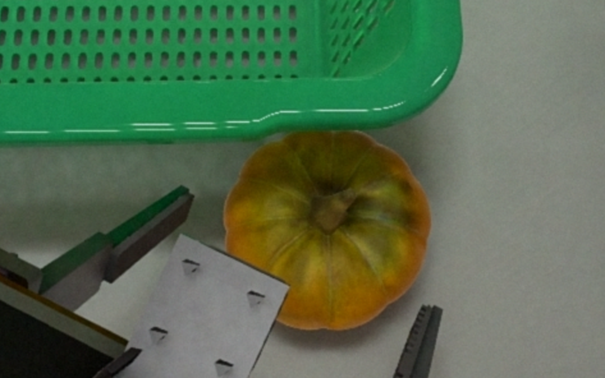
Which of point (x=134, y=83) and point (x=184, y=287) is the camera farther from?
point (x=134, y=83)

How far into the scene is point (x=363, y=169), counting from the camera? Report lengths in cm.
approx. 31.3 centimeters

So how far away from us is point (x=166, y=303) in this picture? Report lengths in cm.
approx. 18.7 centimeters

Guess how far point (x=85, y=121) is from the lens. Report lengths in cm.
approx. 26.1 centimeters

